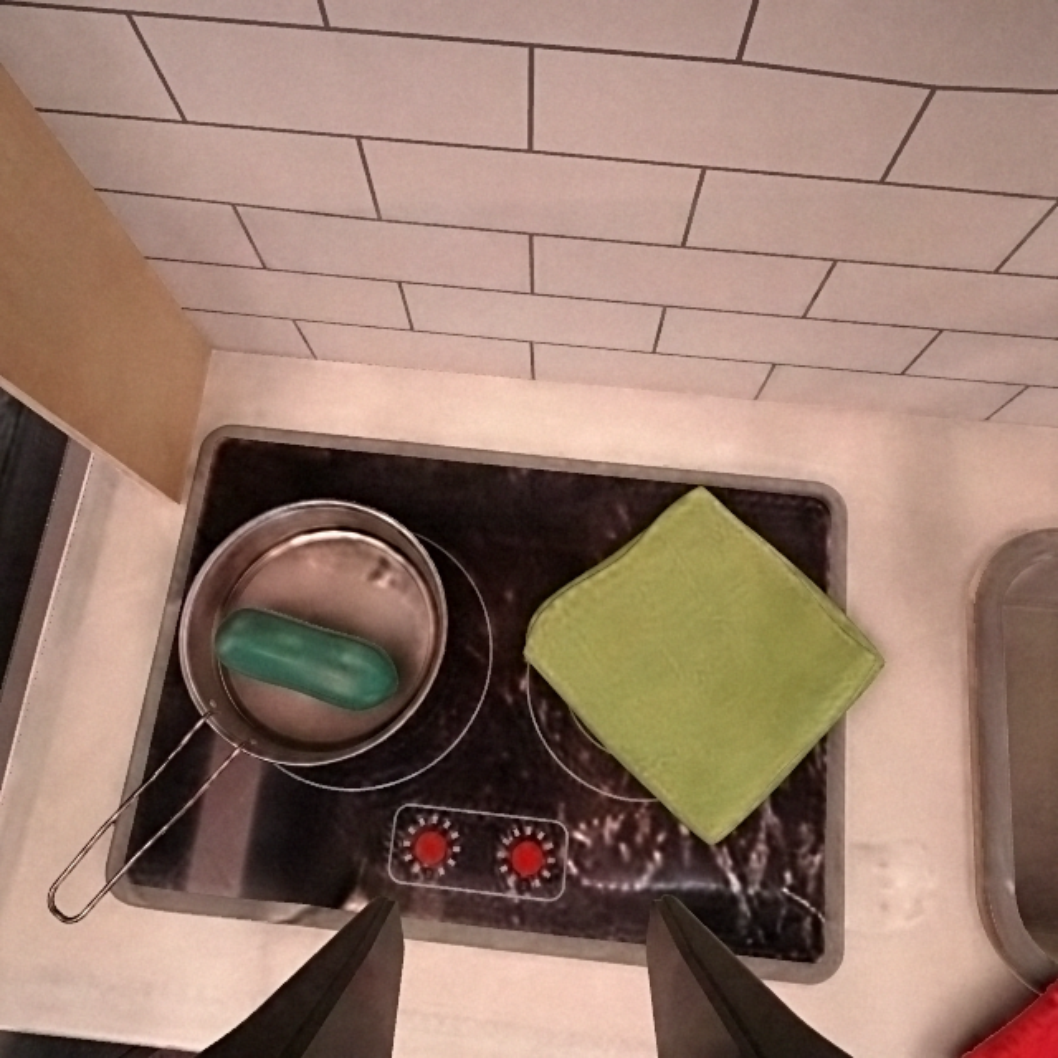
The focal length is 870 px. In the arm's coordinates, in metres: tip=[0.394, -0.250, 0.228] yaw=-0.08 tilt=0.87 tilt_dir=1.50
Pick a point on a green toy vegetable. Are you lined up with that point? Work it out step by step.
Green toy vegetable: pixel (359, 676)
Spot straight below the gripper: (529, 817)
Error right in the image: about -0.063 m
Error up in the image: about 0.050 m
Image right, in the arm's axes = (cos(yaw), sin(yaw)) = (cos(-0.08), sin(-0.08)) = (0.997, -0.080)
Image up, in the arm's axes = (-sin(yaw), cos(yaw)) = (0.080, 0.997)
Move = error right * image right + error up * image up = -0.063 * (0.997, -0.080) + 0.050 * (0.080, 0.997) = (-0.059, 0.055) m
Target = tip + move = (0.394, -0.250) + (-0.059, 0.055) = (0.335, -0.195) m
Distance to move = sqrt((-0.059)^2 + 0.055^2) = 0.081 m
Lined up (within 0.02 m)? 0.081 >= 0.02, so no
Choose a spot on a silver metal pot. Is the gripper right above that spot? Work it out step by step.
Silver metal pot: pixel (371, 589)
Spot straight below the gripper: (529, 817)
Error right in the image: about -0.065 m
Error up in the image: about 0.089 m
Image right, in the arm's axes = (cos(yaw), sin(yaw)) = (cos(-0.08), sin(-0.08)) = (0.997, -0.080)
Image up, in the arm's axes = (-sin(yaw), cos(yaw)) = (0.080, 0.997)
Move = error right * image right + error up * image up = -0.065 * (0.997, -0.080) + 0.089 * (0.080, 0.997) = (-0.058, 0.094) m
Target = tip + move = (0.394, -0.250) + (-0.058, 0.094) = (0.336, -0.156) m
Distance to move = sqrt((-0.058)^2 + 0.094^2) = 0.110 m
Lined up (within 0.02 m)? 0.110 >= 0.02, so no
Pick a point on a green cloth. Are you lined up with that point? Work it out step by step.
Green cloth: pixel (703, 678)
Spot straight below the gripper: (529, 817)
Error right in the image: about 0.068 m
Error up in the image: about 0.053 m
Image right, in the arm's axes = (cos(yaw), sin(yaw)) = (cos(-0.08), sin(-0.08)) = (0.997, -0.080)
Image up, in the arm's axes = (-sin(yaw), cos(yaw)) = (0.080, 0.997)
Move = error right * image right + error up * image up = 0.068 * (0.997, -0.080) + 0.053 * (0.080, 0.997) = (0.072, 0.047) m
Target = tip + move = (0.394, -0.250) + (0.072, 0.047) = (0.466, -0.203) m
Distance to move = sqrt(0.072^2 + 0.047^2) = 0.086 m
Lined up (within 0.02 m)? 0.086 >= 0.02, so no
